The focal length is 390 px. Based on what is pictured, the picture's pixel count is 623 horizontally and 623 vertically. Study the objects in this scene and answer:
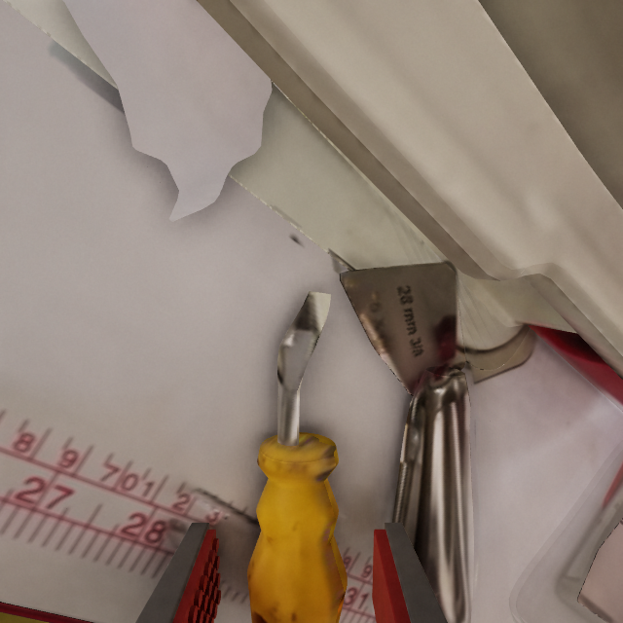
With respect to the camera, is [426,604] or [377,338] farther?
[377,338]

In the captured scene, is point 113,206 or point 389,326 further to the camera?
point 389,326

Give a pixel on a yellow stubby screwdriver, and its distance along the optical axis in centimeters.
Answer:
(298, 566), 9.3 centimeters

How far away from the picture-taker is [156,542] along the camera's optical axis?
0.102 m

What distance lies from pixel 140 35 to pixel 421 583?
0.126m

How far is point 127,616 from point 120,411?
0.187ft

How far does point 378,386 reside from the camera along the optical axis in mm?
120

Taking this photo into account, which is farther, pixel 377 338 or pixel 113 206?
pixel 377 338

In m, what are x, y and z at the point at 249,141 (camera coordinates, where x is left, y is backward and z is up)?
(0.013, -0.081, 0.036)

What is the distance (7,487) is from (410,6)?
0.116 meters

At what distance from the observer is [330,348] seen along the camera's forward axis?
0.112 meters

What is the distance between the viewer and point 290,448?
0.318 ft

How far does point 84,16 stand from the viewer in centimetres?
7.1

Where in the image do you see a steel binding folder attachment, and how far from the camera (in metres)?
[440,444], 0.114 metres

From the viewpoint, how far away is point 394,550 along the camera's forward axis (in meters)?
0.093

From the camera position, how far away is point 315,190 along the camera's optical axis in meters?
0.103

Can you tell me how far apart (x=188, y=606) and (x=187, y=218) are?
8.5 centimetres

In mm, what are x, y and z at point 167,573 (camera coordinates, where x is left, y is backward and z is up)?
(32, -86, -59)

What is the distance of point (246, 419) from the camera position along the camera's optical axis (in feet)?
0.349
